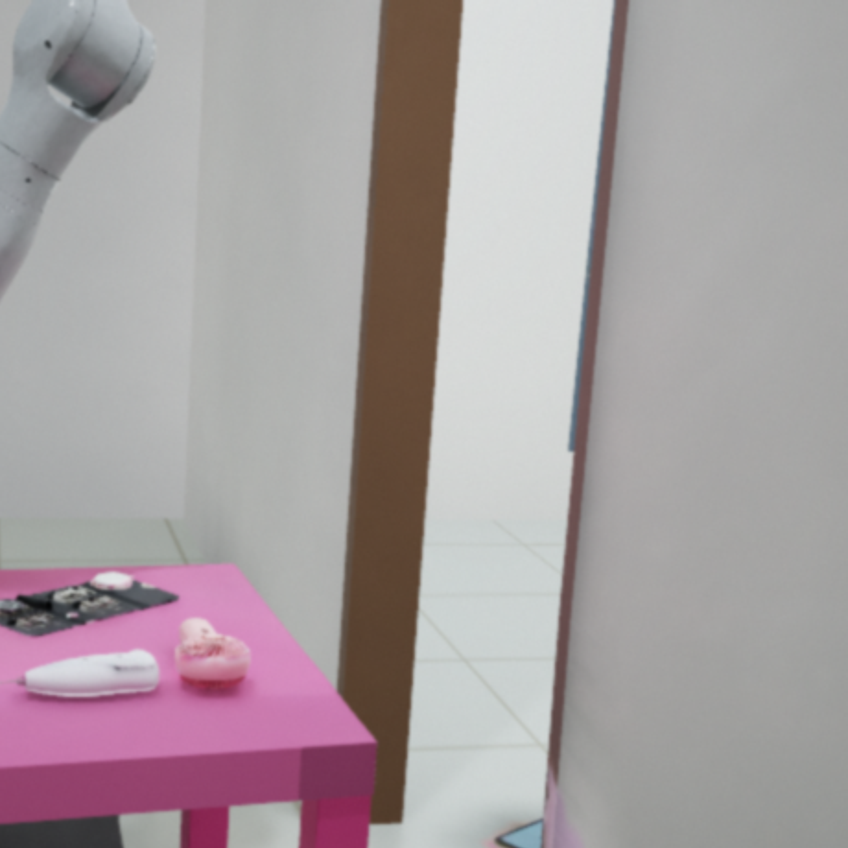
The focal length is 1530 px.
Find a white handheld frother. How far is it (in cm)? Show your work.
Position in the image: (85, 673)
Edge pixels: (16, 682), (158, 668)
Size in pixels = √((158 - 16)² + (682 - 668)²) = 143 px
True size ≈ 12.5 cm
Depth = focal length · true size / size in pixels = 1530 · 12.5 / 143 = 133.7 cm
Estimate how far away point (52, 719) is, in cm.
130.2
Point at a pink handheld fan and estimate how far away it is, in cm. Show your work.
Position in the image: (205, 646)
Edge pixels: (175, 648), (250, 661)
Size in pixels = √((250 - 175)² + (661 - 648)²) = 76 px
True size ≈ 6.9 cm
Depth = focal length · true size / size in pixels = 1530 · 6.9 / 76 = 138.9 cm
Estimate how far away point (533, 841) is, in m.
2.16
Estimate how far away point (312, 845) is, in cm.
131.0
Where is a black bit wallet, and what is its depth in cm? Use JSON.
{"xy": [144, 596], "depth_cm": 165.1}
